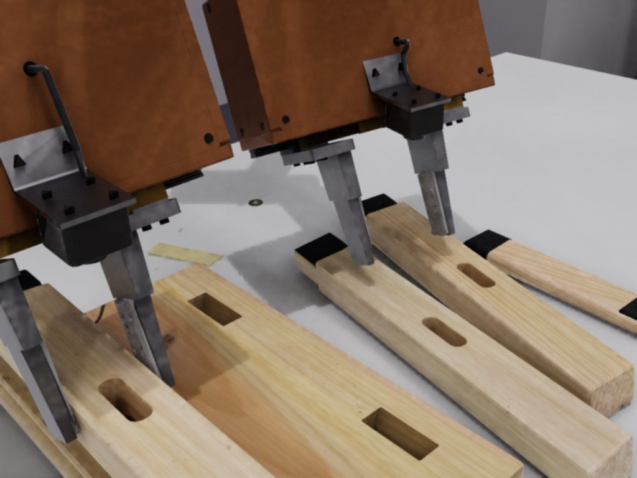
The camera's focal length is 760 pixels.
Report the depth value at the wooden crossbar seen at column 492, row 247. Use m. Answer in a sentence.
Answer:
The depth is 0.503 meters.
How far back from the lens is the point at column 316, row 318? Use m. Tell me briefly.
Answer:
About 0.458 meters from the camera.
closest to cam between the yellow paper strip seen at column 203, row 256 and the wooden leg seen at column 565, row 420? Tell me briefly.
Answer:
The wooden leg, it seems.
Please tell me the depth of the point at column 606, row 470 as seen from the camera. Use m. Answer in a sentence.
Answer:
Its depth is about 0.325 meters.
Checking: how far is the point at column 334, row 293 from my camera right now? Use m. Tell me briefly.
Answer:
Maybe 0.462 meters.
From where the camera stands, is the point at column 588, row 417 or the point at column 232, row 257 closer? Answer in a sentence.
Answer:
The point at column 588, row 417 is closer.
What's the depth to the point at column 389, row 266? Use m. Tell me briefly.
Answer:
Maybe 0.508 meters.
